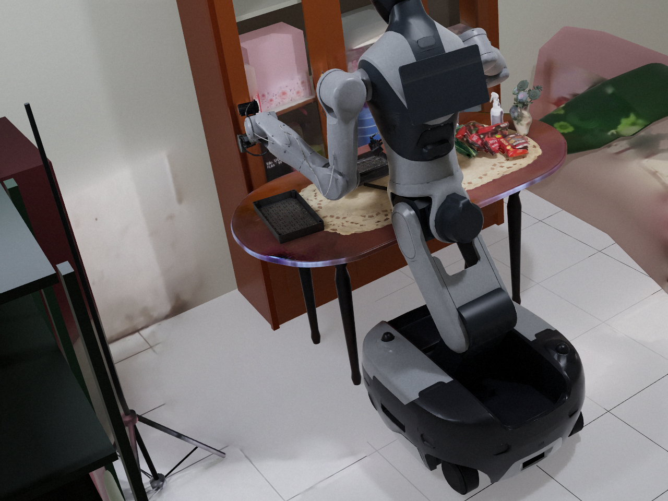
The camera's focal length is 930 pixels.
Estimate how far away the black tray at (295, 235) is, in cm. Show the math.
Actual size ≈ 17.7 cm
Edges: (264, 223), (312, 208)
Size in the image = √((312 - 264)² + (223 - 208)²) = 50 px
Distance = focal length × actual size / size in the image = 930 × 17.7 / 50 = 329.2 cm
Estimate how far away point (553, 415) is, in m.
2.888
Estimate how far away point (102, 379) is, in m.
2.046
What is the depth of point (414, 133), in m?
2.770
